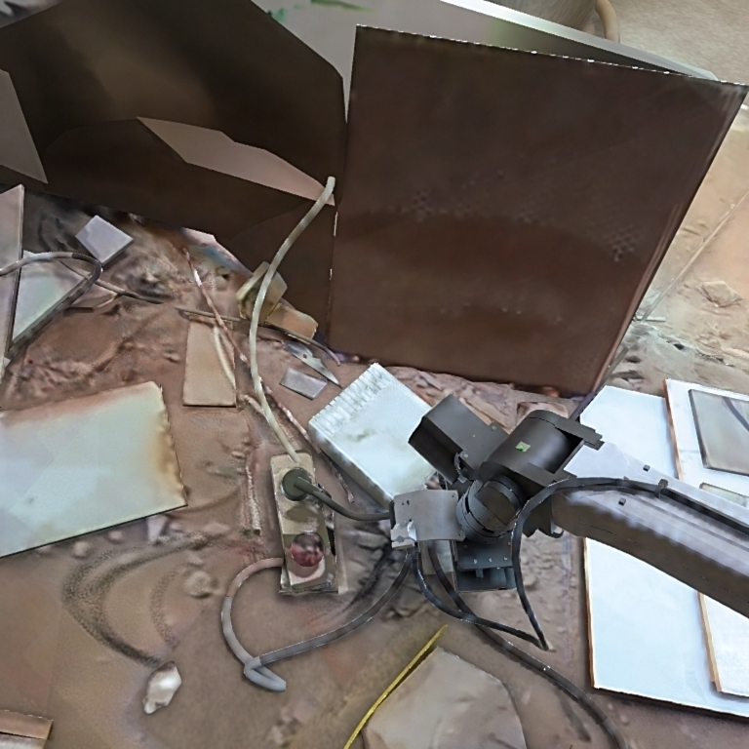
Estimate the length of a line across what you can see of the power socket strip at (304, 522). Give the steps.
Real size ≈ 6.6 cm
Endpoints: (279, 524), (333, 520)
Apparent size = √((333 - 279)² + (524 - 520)²) = 54 px
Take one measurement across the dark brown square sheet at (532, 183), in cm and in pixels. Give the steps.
Real size ≈ 40.7 cm
Endpoints: (502, 384), (552, 54)
Apparent size = √((552 - 502)² + (384 - 54)²) = 334 px
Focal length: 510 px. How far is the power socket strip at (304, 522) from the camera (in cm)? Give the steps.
Distance from the camera = focal length × real size / apparent size = 510 × 6.6 / 54 = 62.3 cm
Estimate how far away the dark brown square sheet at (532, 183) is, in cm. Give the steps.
Distance from the camera = focal length × real size / apparent size = 510 × 40.7 / 334 = 62.1 cm
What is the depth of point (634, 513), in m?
0.333
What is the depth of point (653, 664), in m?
0.577
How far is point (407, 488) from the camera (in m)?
0.619
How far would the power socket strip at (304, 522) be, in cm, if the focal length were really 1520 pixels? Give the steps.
Distance from the camera = focal length × real size / apparent size = 1520 × 6.6 / 54 = 185.8 cm
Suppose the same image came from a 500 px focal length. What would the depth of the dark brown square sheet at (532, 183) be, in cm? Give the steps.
Distance from the camera = focal length × real size / apparent size = 500 × 40.7 / 334 = 60.9 cm
